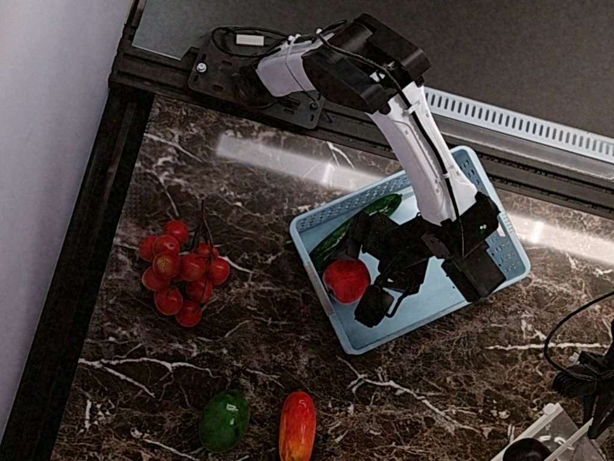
1. In this photo, does the dark green produce at (x=216, y=421) lie less than 0.7 m from the point the shot was taken from? Write 1 for yes and 0 for no.
0
2. What's the camera's distance to point (x=212, y=209)?
about 1.57 m
3. The red orange mango at (x=304, y=421): less than 1 m from camera? Write 1 for yes and 0 for no.
0
4. how far the red orange mango at (x=304, y=421) from point (x=212, y=209)
about 0.34 m
5. Can you estimate how far point (x=474, y=278) is from the dark green produce at (x=216, y=421)?
about 0.40 m
6. Looking from the camera, how much further away is point (x=602, y=32) than point (x=474, y=278)?
about 0.36 m
7. What is the depth value of point (x=538, y=300)?
about 1.60 m
